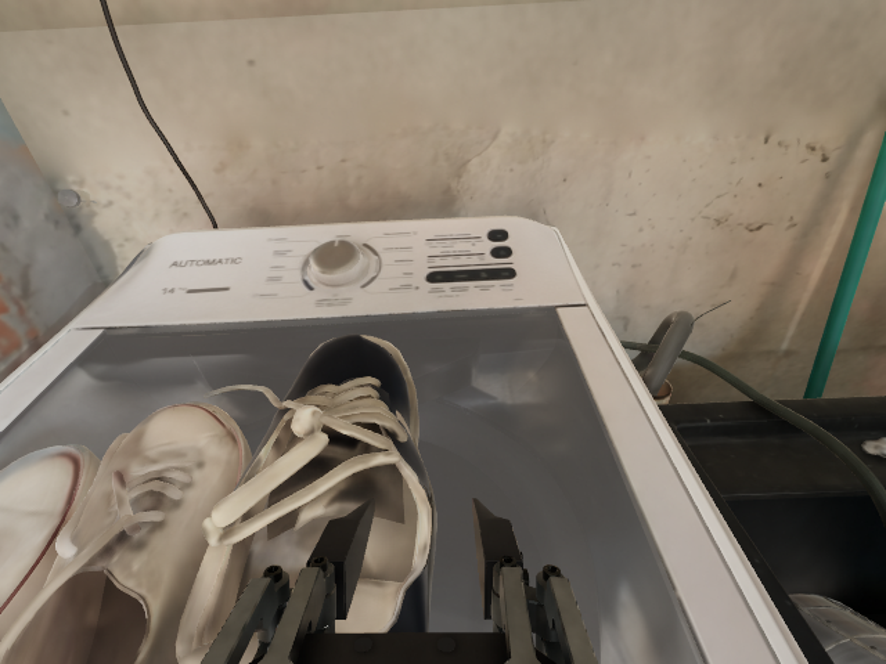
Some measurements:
Say whether the arm needs to shift left or right to align with the silver washer dial @ column 346, row 264. Reply in plain English.
To center on the silver washer dial @ column 346, row 264, the arm must translate left.
Gripper-to-white washing machine @ column 263, row 255 alignment offset, please. No need to be exact. Reply in plain English.
In the wrist camera view, aligning the jaws with the white washing machine @ column 263, row 255 takes a move of 8 in to the left and 6 in up.
gap between jaw tips and the grey drain hose @ column 655, row 367? No need to be exact. Reply in plain English.
Distance from the claw tips to the grey drain hose @ column 655, row 367 is estimated at 18 in.
Say how far the tool tip is from pixel column 137, row 475. No need to be exact. Reply in plain English.
The Euclidean distance from the gripper fingertips to pixel column 137, row 475 is 7 in.
Could you estimate how far pixel column 626, row 378 is from the fingertips of the gripper? No need to be exact. Reply in plain English.
From the end effector fingertips to pixel column 626, row 378 it is 9 in.
Left or right: where is pixel column 359, row 477 relative to the jaws? Reply in plain English.
Relative to my fingers, pixel column 359, row 477 is on my left.
